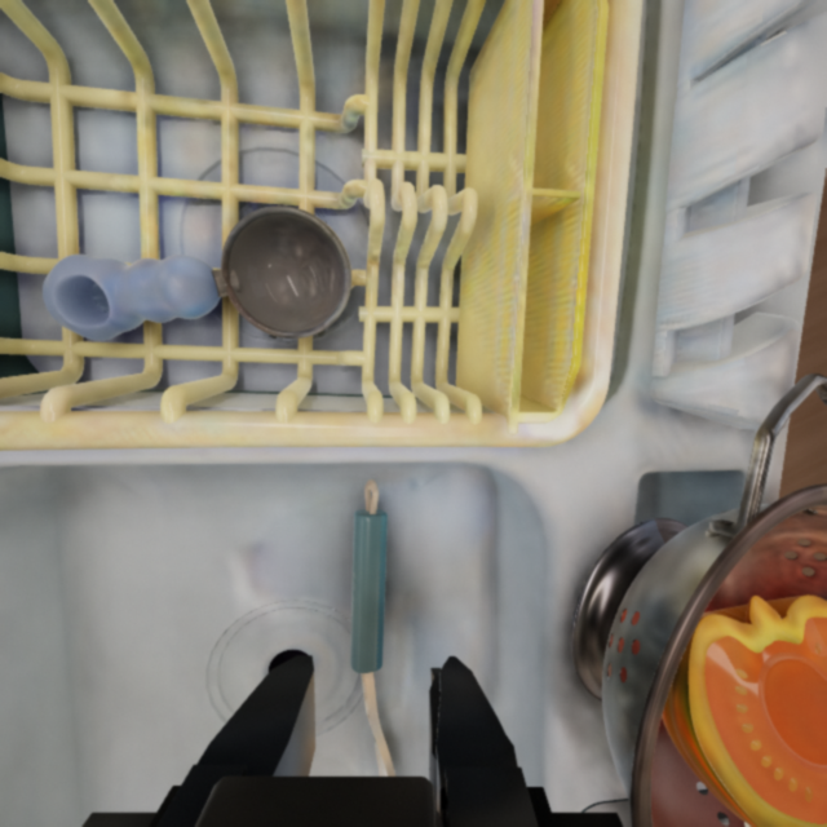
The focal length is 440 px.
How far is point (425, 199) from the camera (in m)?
0.125
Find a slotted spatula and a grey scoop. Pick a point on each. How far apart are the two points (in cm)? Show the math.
Slotted spatula: at (366, 601), depth: about 16.5 cm
Grey scoop: at (313, 270), depth: about 14.6 cm
Gap across the image: about 11.9 cm
Depth gap = 16.5 - 14.6 = 1.9 cm
Straight-line distance = sqrt(gap across the image^2 + depth gap^2) = sqrt(11.9^2 + 1.9^2) = 12.1 cm
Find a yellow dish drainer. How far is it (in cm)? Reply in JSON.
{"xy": [534, 113], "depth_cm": 10.3}
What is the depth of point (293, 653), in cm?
20.6
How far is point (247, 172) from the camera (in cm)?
15.0
